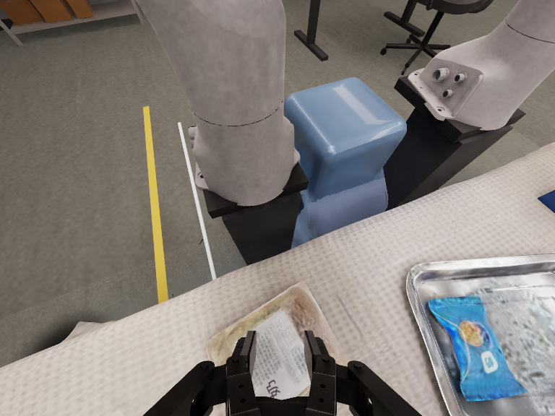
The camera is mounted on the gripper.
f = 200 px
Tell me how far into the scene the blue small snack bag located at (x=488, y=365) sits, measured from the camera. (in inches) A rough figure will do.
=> Looks like 9 in.
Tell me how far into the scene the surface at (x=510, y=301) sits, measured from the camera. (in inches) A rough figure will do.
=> Looks like 11 in.
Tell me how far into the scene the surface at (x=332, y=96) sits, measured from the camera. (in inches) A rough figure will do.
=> Looks like 17 in.
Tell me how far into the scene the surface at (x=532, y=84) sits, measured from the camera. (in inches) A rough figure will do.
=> Looks like 14 in.
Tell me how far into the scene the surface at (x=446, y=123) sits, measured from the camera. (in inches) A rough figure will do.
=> Looks like 17 in.
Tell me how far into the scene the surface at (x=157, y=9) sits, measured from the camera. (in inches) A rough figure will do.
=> Looks like 5 in.
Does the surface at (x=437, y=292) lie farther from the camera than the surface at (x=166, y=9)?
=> Yes
